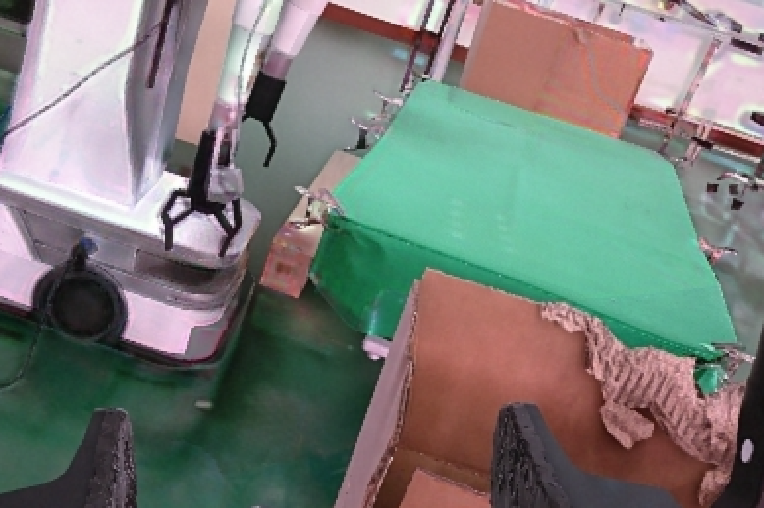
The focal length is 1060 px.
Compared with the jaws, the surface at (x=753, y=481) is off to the right.
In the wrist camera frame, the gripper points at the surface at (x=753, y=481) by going down.
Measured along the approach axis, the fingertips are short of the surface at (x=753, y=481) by 13.4 centimeters.
